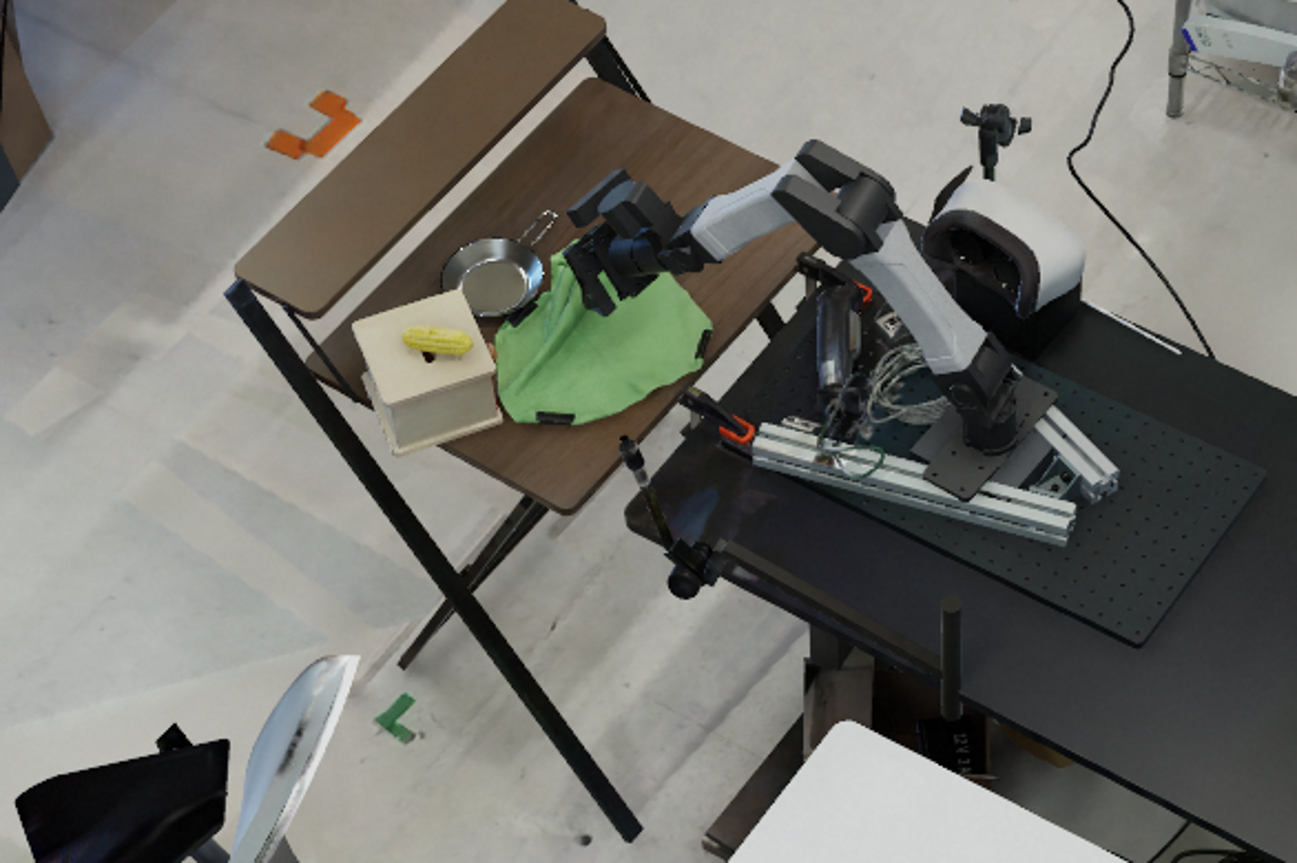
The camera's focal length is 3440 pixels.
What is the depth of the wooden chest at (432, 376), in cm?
443.0
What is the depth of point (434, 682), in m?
5.052
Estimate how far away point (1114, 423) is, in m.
4.243
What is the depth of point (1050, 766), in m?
4.836
